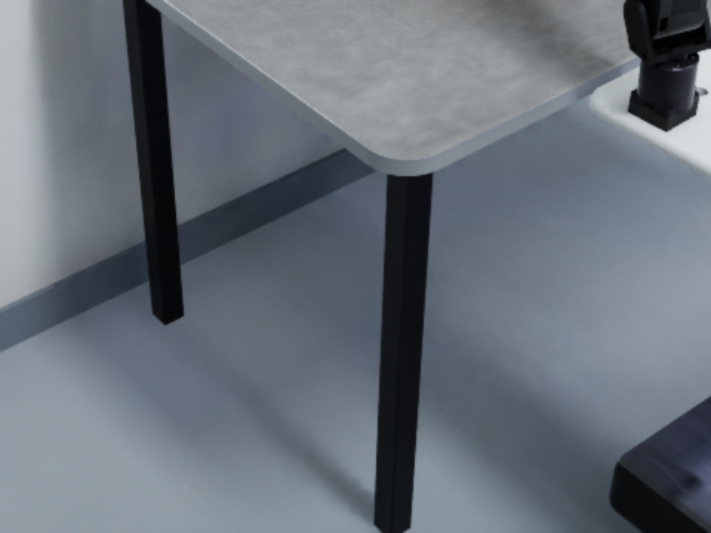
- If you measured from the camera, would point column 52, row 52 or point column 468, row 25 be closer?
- point column 468, row 25
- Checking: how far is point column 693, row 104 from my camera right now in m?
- 1.64 metres
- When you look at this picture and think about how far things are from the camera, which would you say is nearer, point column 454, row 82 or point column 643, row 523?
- point column 454, row 82
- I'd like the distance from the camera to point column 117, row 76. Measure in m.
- 2.31 metres
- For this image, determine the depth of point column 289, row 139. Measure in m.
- 2.64 metres
